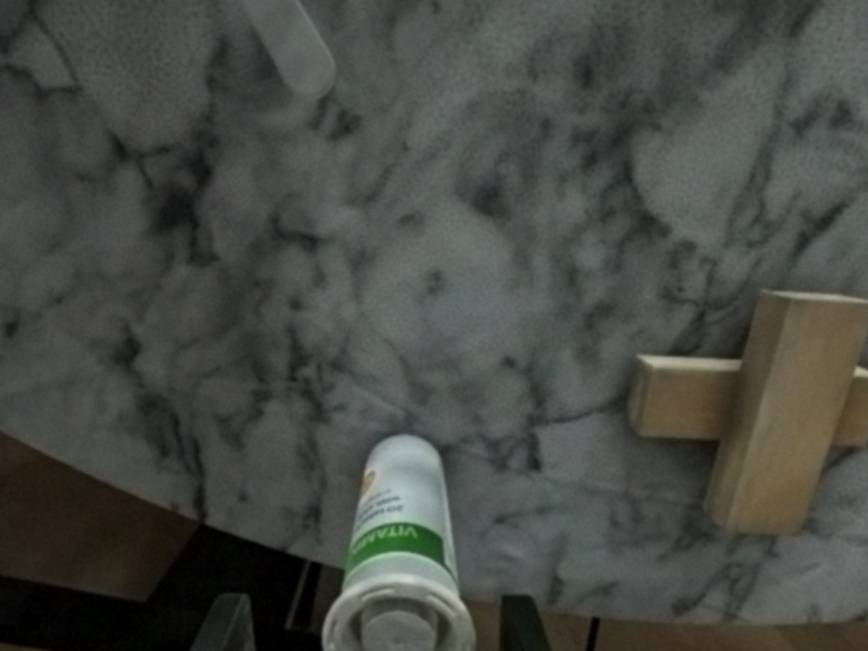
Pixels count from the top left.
> Fingertips: closer than 0.07 metres to the wooden block at pixel <744, 492>?
No
> Fingertips: closer than 0.09 metres to the spot at <557, 27>?
No
> Fingertips: closer than 0.09 metres to the spot at <831, 148>?
No
